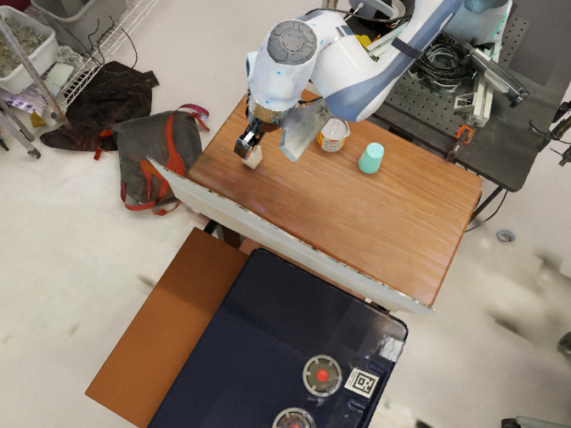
Input: Point [218, 248] and the grey bag at pixel [178, 138]: which one is nearer to the camera? Format: JSON
Output: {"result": "point [218, 248]"}
Input: Depth to the clamp at pixel [465, 132], please. Give it in metres. Format: JSON
Output: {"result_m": 1.13}
Input: Compare point [336, 196] with point [176, 22]: which one is closer to the camera? Format: JSON
Output: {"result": "point [336, 196]"}
Input: Point [553, 222] farther than point [429, 68] by in metres? Format: JSON
Output: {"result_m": 0.75}
Input: How far from the camera would you say point [549, 20] is in metres? Format: JSON
Output: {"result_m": 1.33}
Input: Estimate how far the grey bag at pixel [178, 138] lies from the clamp at pixel [465, 132] in the physical scene. Give it in metres. Format: JSON
Output: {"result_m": 1.11}
Input: Say the depth of point [44, 161]. Give it in metres. Format: JSON
Output: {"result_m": 1.90}
